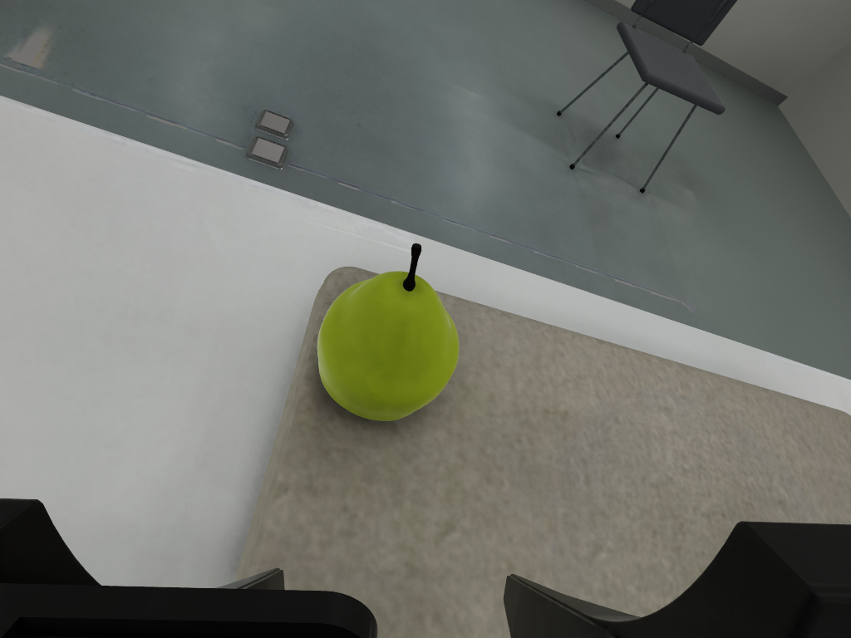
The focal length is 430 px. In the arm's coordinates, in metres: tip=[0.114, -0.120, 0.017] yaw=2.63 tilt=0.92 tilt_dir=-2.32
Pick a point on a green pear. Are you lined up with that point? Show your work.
Green pear: at (375, 341)
Where the gripper would land if it went straight down: (357, 583)
Error right in the picture ≈ -0.017 m, ignoring height (the point only appears right of the landing spot because of the viewpoint)
Error up in the picture ≈ 0.087 m
Picture right, in the arm's axes = (cos(yaw), sin(yaw)) = (cos(2.63), sin(2.63)) = (-0.872, 0.490)
Picture up, in the arm's axes = (-sin(yaw), cos(yaw)) = (-0.490, -0.872)
Move = error right × picture right + error up × picture up = -0.017 × (-0.872, 0.490) + 0.087 × (-0.490, -0.872) = (-0.028, -0.084) m
New position = tip + move = (0.114, -0.120) + (-0.028, -0.084) = (0.086, -0.204) m
Length of the move = √((-0.028)² + (-0.084)²) = 0.089 m
Lined up (within 0.02 m)? 0.089 ≥ 0.02, so no
